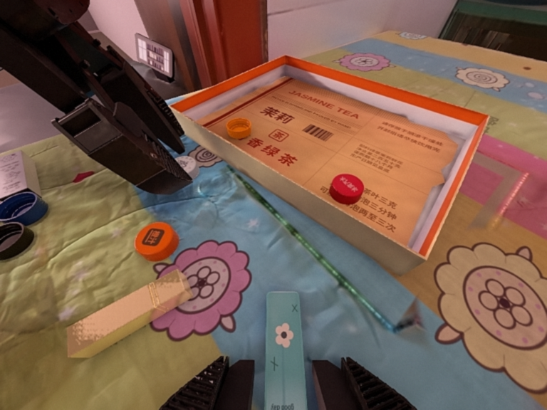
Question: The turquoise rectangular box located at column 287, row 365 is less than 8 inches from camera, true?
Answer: yep

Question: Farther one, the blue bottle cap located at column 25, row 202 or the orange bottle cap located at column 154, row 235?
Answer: That would be the blue bottle cap.

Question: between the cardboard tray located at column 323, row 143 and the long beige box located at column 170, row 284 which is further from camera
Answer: The cardboard tray is the farther one.

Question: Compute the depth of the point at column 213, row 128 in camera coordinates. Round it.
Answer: Maybe 11 inches.

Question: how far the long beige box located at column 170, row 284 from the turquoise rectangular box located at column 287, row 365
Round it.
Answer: Close to 3 inches.

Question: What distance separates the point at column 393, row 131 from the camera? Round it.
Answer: Looks like 11 inches.

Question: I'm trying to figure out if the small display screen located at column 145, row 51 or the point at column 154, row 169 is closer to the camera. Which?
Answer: Going with the point at column 154, row 169.

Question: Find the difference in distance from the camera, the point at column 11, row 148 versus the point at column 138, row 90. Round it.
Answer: Around 11 inches deeper.

